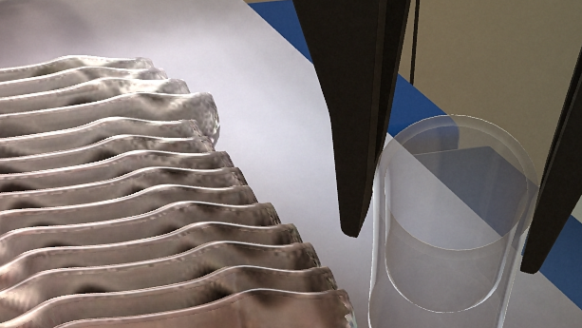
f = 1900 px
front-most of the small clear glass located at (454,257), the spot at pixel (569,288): The small clear glass located at (454,257).
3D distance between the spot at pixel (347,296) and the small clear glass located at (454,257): 0.147 metres.
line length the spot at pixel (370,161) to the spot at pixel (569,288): 0.952 metres.
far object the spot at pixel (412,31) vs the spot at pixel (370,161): The spot at pixel (412,31).
